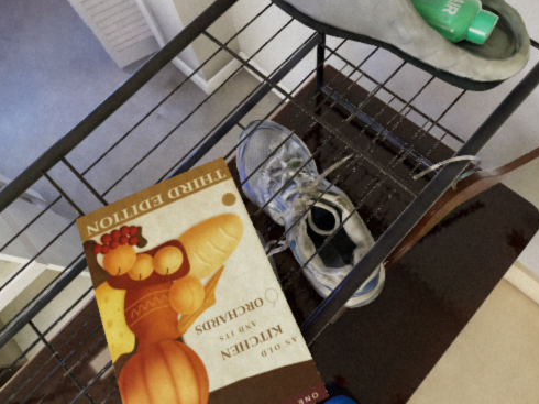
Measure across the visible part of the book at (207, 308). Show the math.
Real size ≈ 13.0 cm
Endpoints: (110, 352), (275, 278)
Apparent size = √((275 − 110)² + (352 − 278)²) = 181 px
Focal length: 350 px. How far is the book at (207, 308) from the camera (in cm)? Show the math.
Distance = focal length × real size / apparent size = 350 × 13.0 / 181 = 25.1 cm
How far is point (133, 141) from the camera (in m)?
1.60
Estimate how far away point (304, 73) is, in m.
1.33
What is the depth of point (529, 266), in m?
1.17
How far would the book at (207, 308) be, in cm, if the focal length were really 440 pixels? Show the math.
Distance = focal length × real size / apparent size = 440 × 13.0 / 181 = 31.6 cm
